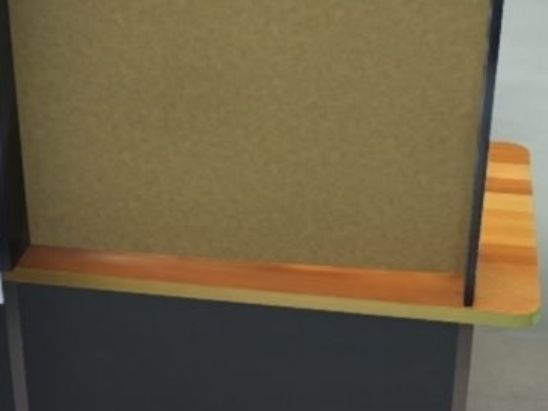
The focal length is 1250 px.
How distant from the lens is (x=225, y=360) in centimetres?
94.6

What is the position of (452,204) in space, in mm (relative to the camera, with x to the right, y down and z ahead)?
(128, 0, 896)

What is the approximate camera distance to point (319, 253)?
93.3 cm

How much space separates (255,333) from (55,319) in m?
0.151

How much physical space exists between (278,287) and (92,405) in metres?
0.185

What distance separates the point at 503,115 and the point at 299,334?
5.889 ft

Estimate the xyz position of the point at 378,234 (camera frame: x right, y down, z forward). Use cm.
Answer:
(7.6, 2.2, 91.8)

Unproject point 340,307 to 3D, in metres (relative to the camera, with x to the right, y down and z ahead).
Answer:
(0.048, 0.073, 0.903)

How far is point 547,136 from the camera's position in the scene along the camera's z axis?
254.3cm

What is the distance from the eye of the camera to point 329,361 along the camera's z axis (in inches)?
36.77

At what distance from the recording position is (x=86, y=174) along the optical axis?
92.8 centimetres

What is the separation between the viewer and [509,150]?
112.5cm

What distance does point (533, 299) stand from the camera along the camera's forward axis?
0.897 meters

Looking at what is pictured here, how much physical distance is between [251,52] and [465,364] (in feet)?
0.911

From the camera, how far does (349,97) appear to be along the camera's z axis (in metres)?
0.866

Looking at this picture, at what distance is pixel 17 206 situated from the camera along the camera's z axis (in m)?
0.929
